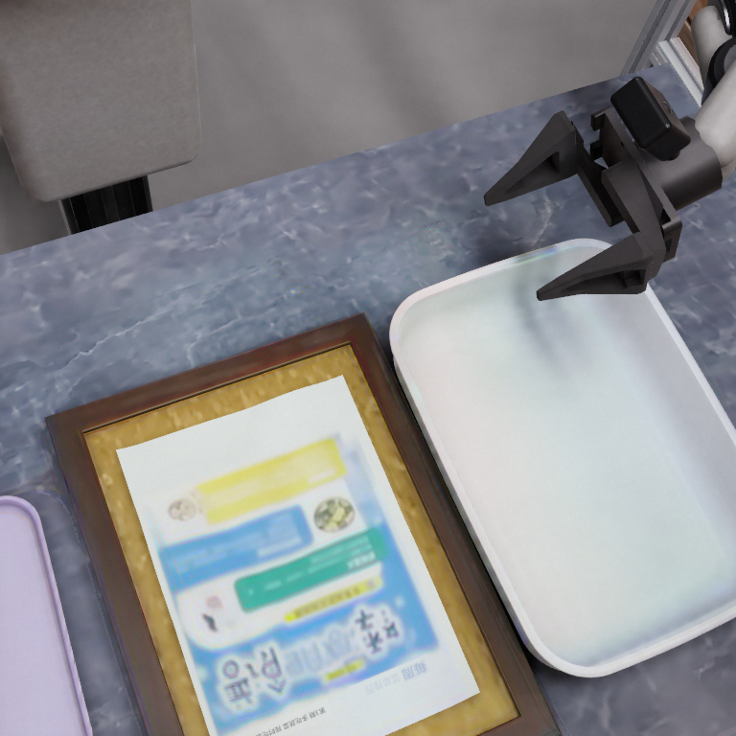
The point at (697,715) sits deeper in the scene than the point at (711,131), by 16.8 cm.
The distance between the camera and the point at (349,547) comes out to 83.8 cm.
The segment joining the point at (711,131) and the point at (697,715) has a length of 48.0 cm.
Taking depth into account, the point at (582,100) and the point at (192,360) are 51.6 cm apart.
